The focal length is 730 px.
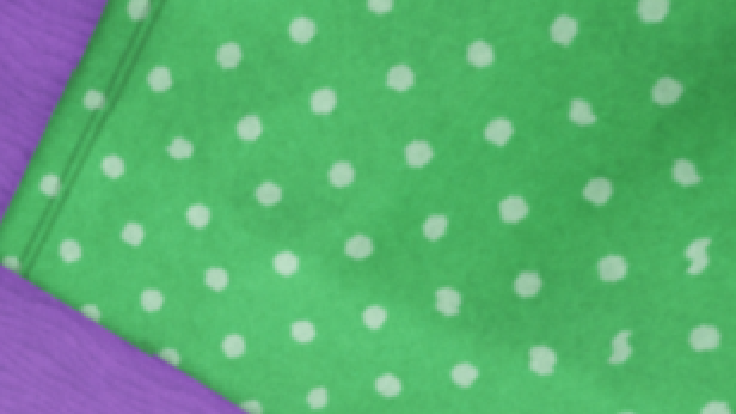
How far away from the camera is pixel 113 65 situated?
248 millimetres

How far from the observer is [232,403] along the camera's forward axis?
0.862ft

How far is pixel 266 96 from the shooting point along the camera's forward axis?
25.1cm

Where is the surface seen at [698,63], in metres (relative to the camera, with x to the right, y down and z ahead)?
(0.093, -0.042, 0.258)

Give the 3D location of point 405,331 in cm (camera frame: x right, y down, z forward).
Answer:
(1.0, 4.3, 26.1)

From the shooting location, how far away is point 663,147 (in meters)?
0.26

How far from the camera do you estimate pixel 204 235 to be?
0.26 meters

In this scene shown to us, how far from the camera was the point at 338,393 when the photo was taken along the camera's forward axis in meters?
0.26

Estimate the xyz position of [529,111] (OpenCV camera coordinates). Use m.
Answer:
(0.047, -0.029, 0.256)

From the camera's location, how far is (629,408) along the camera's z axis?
0.877 ft

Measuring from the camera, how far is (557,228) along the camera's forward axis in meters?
0.26

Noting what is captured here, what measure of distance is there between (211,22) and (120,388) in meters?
0.14

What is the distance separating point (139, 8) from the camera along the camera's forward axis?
0.809 feet
